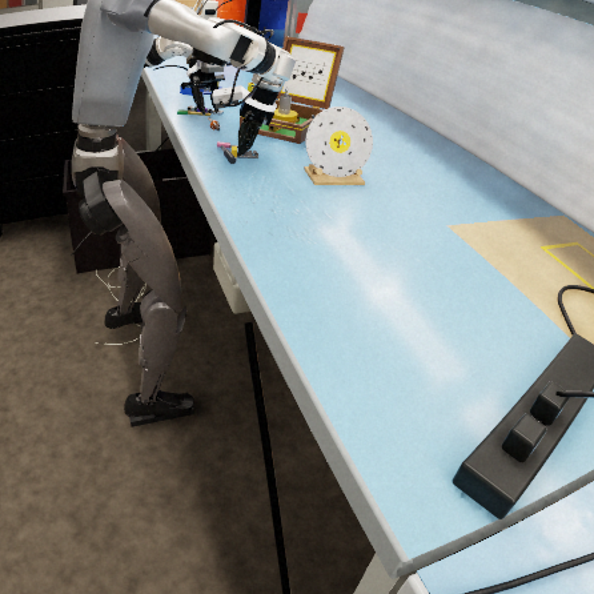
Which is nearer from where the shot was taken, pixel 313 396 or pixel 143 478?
pixel 313 396

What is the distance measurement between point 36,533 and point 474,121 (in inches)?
59.02

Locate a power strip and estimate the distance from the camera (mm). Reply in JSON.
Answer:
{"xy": [525, 436], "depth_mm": 409}

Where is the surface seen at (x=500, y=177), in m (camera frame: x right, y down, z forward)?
(0.465, -0.281, 1.103)

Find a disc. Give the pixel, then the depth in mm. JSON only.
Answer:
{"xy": [330, 159], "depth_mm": 920}

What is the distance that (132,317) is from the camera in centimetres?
164.2

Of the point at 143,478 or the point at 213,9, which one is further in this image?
the point at 213,9

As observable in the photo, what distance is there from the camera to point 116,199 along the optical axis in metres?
0.98

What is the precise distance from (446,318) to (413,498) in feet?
0.92

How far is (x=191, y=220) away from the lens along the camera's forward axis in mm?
1997

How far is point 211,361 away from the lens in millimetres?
1631

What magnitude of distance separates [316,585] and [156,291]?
2.558 feet

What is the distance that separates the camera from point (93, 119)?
0.93 meters

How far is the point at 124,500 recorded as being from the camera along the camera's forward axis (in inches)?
46.95

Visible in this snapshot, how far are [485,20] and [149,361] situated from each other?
47.69 inches

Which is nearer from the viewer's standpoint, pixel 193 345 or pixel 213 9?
pixel 193 345

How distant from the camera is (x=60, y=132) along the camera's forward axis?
6.175ft

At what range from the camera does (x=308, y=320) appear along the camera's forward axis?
0.61 meters

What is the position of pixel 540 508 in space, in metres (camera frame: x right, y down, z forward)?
(0.250, 0.217, 0.456)
